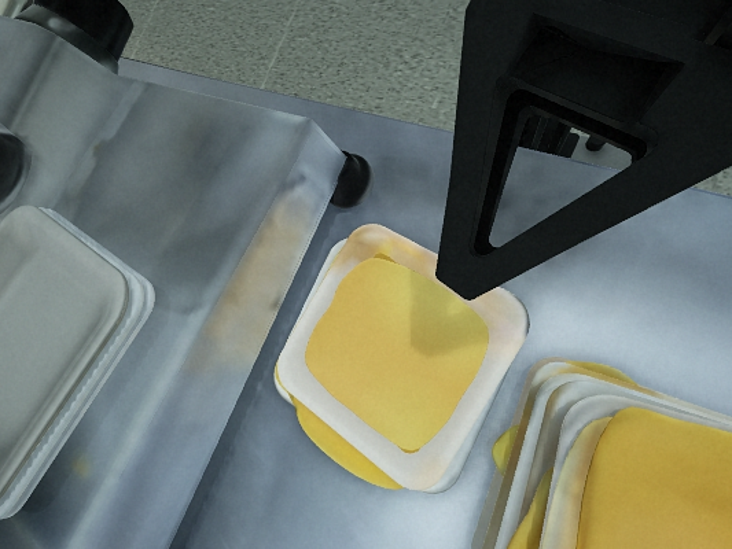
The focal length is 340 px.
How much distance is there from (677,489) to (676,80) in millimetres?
143

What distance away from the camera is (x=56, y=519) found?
0.164 meters

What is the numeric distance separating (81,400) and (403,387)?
6.69 inches

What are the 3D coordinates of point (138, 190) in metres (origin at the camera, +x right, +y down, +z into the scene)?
(-0.155, -0.057, 0.219)

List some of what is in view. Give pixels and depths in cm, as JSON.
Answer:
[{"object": "white foam tray", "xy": [22, 305], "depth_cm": 18.9}, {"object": "cheese tray", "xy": [396, 347], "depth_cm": 21.7}]

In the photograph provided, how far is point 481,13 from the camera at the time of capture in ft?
0.261

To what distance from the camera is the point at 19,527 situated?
0.168 meters

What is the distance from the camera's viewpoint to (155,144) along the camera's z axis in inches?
8.95

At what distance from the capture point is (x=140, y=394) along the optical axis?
174 millimetres

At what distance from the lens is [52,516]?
16.5cm

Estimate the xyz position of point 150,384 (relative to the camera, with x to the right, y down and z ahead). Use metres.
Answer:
(-0.116, 0.059, 0.174)

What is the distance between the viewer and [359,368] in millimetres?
221

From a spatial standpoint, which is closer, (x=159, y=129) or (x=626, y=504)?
(x=626, y=504)

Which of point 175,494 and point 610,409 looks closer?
point 610,409

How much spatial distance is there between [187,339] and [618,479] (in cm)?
20.2

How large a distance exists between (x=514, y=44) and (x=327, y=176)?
6.52 inches

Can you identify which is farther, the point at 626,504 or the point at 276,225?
the point at 276,225

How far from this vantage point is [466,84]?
0.291ft
